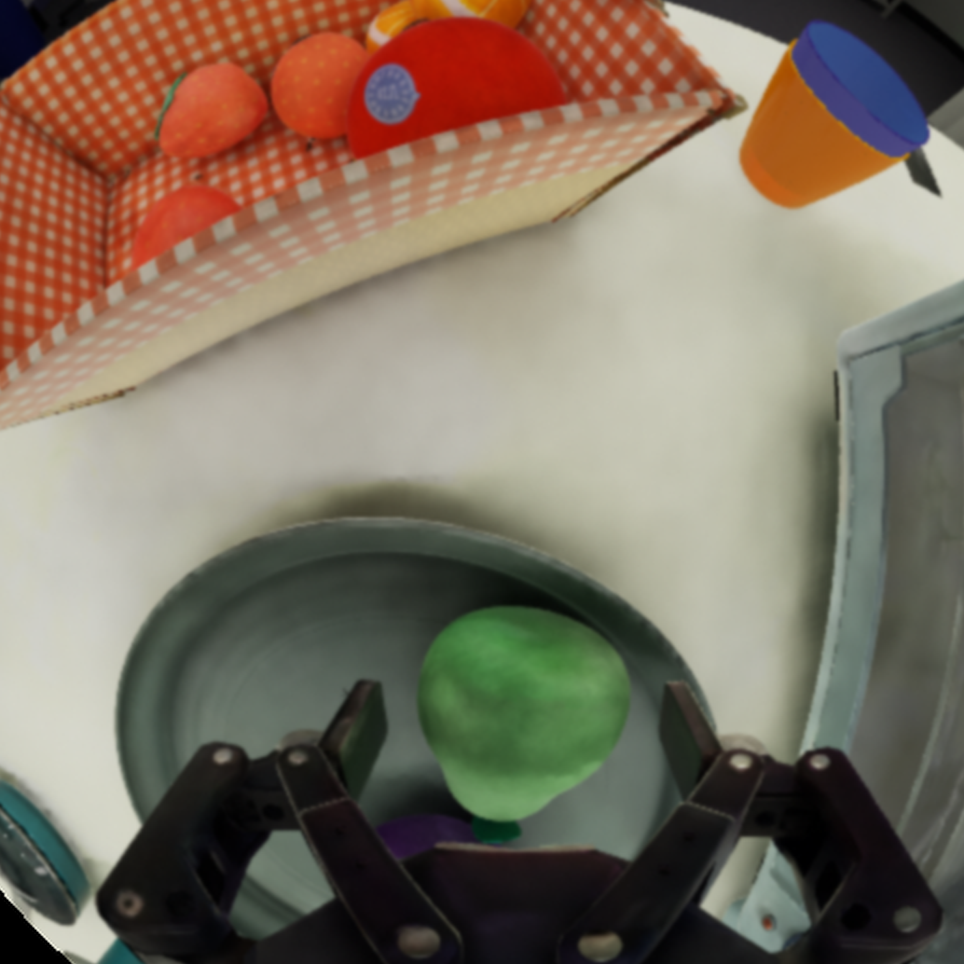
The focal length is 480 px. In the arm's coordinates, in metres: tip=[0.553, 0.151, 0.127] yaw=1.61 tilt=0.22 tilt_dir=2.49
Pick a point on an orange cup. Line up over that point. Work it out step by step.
Orange cup: pixel (794, 119)
Spot straight below the gripper: (511, 658)
Error right in the image ≈ 0.119 m
Error up in the image ≈ 0.229 m
Image right, in the arm's axes = (cos(yaw), sin(yaw)) = (cos(1.61), sin(1.61)) = (-0.039, 0.999)
Image up, in the arm's axes = (-sin(yaw), cos(yaw)) = (-0.999, -0.039)
Move = error right × image right + error up × image up = 0.119 × (-0.039, 0.999) + 0.229 × (-0.999, -0.039) = (-0.233, 0.110) m
New position = tip + move = (0.553, 0.151) + (-0.233, 0.110) = (0.320, 0.261) m
Length of the move = √((-0.233)² + 0.110²) = 0.258 m
Lined up to begin with (within 0.02 m)? 0.258 ≥ 0.02, so no
